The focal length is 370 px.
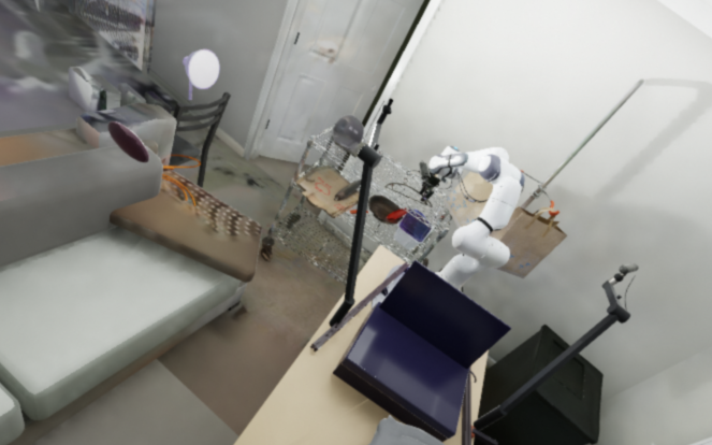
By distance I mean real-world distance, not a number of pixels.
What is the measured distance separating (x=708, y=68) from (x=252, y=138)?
299.3 centimetres

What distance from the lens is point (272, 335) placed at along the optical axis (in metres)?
2.252

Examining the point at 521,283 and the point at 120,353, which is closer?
the point at 120,353

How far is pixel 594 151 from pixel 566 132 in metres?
0.182

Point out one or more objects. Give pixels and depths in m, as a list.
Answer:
- flattened brown packaging (323,182): 2.333 m
- wire rack (266,250): 2.584 m

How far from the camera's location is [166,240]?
169.9 cm

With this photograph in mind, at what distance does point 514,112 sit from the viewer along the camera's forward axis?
6.697 feet

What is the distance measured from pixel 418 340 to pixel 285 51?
233.7 cm

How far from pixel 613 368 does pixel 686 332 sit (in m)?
0.511

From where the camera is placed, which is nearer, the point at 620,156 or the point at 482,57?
the point at 620,156

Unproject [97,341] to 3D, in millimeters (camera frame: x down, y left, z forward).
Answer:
(434, 914, 1448)

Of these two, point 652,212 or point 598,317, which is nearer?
point 652,212

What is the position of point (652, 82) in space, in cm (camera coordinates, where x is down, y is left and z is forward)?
(-69.6, -148.0, 164.9)

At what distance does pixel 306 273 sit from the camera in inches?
106.49

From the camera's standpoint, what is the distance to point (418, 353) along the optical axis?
49.12 inches

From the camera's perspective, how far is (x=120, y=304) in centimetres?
157.4

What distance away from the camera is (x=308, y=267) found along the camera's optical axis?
108.55 inches

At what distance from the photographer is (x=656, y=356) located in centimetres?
206.6
